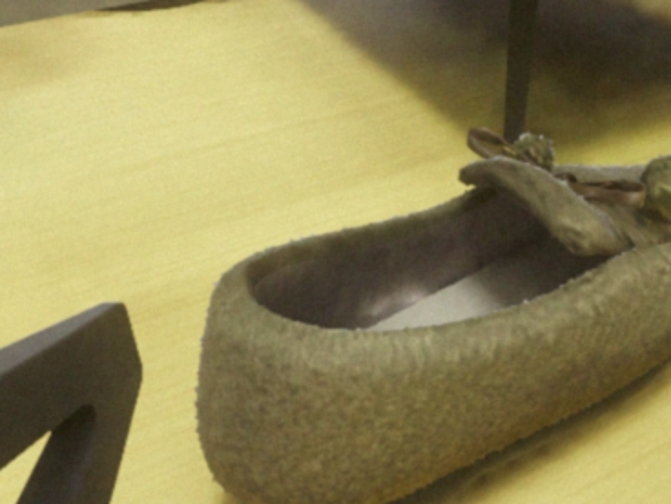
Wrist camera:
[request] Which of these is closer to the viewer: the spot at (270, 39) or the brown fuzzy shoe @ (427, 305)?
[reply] The brown fuzzy shoe @ (427, 305)
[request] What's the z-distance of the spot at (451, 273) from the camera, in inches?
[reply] 10.6 inches
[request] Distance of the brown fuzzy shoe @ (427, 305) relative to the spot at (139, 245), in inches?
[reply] 6.6 inches
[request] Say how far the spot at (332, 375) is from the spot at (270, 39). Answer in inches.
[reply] 18.2 inches
